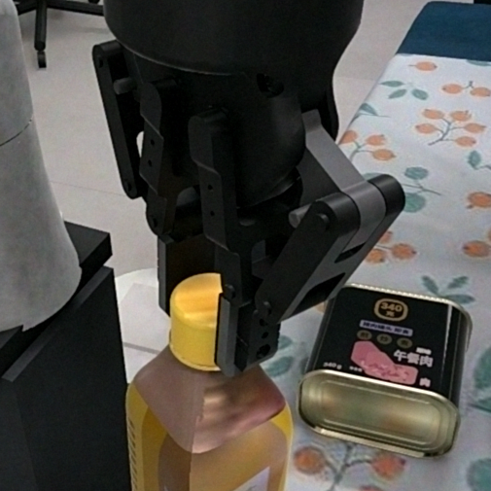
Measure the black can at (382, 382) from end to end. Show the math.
Real size ≈ 10.2 cm
Edge pixels: (370, 447), (401, 290)
Apparent size = sqrt((401 - 370)^2 + (447 - 290)^2) = 160 px
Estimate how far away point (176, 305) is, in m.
0.305
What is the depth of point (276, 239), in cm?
27.5
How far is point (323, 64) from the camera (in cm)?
22.0
